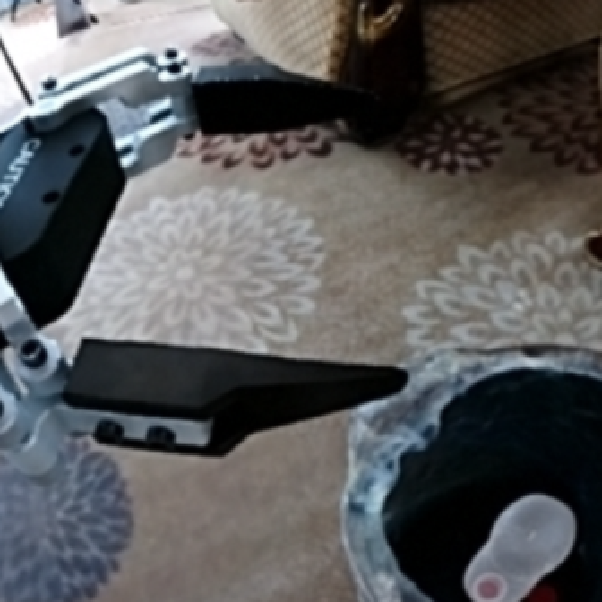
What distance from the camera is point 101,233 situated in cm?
14.7

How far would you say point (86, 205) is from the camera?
5.40 inches

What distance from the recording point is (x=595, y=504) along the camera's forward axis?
450 mm

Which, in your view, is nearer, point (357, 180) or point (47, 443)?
point (47, 443)

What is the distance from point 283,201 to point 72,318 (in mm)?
425

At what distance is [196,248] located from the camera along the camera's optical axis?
92.1cm

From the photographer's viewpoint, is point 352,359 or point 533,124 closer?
point 352,359

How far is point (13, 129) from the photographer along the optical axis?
0.147 meters

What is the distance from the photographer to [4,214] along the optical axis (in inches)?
4.76

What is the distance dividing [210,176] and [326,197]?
0.840ft

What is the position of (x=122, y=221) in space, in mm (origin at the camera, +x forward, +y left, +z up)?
(1000, 341, 143)

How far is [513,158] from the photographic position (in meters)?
0.962

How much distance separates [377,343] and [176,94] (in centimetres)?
60.4

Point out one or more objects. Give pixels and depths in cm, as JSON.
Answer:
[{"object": "translucent plastic bottle", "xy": [520, 538], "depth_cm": 31.5}]

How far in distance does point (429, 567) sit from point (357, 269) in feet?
1.505

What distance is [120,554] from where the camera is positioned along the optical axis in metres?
0.579

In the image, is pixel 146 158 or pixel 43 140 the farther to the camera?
pixel 146 158

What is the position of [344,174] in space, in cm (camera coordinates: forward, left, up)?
(100.3, -8.3, 23.6)
